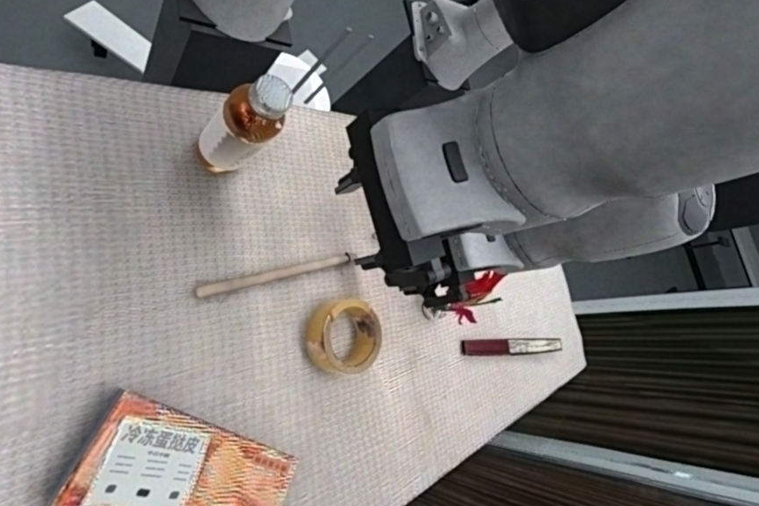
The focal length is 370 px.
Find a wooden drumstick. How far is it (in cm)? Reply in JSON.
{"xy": [243, 281], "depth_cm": 45.9}
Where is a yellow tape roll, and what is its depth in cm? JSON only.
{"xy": [358, 360], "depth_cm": 50.7}
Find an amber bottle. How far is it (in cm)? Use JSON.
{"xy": [226, 148], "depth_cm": 42.3}
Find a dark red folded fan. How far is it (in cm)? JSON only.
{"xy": [533, 347], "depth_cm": 79.4}
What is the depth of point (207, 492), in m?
0.353
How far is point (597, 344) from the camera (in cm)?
108.9
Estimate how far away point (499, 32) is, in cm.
74.1
